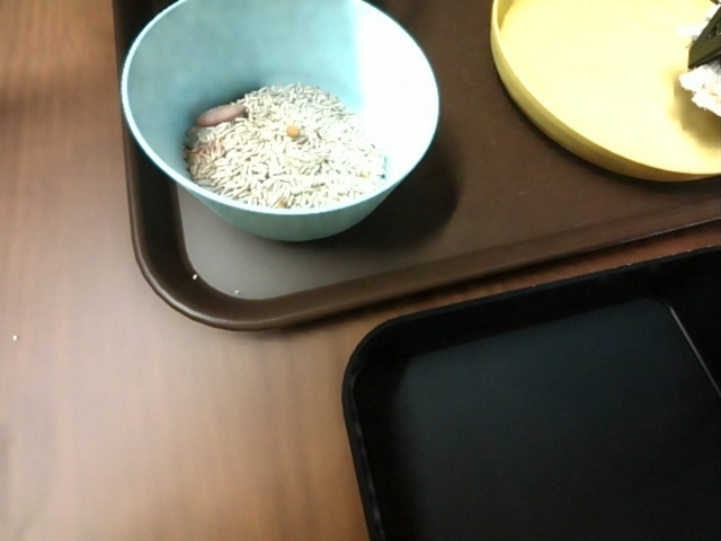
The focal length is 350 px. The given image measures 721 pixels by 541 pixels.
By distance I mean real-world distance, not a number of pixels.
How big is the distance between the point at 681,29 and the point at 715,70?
3.4 cm

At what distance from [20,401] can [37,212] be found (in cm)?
8.2

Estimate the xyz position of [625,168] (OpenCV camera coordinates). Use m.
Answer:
(0.142, -0.055, 0.190)

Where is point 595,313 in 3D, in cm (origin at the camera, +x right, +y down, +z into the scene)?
(11.5, 2.1, 17.3)

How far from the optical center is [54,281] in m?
0.149

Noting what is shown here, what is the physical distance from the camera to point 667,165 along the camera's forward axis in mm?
211

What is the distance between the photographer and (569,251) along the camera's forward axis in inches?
6.52

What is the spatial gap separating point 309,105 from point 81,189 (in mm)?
117

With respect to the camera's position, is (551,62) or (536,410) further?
(551,62)

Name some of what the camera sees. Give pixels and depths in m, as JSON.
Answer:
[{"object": "light blue bowl", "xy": [229, 50], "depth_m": 0.169}]

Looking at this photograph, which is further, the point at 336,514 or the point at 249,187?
the point at 249,187

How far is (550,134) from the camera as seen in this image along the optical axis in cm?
19.9

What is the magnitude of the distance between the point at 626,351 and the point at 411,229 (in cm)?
11.7

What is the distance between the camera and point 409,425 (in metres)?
0.143

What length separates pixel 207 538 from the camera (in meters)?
0.125

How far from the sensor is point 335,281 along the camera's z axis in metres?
0.162

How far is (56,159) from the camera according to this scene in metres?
0.170

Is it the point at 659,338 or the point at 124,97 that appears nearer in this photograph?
the point at 124,97
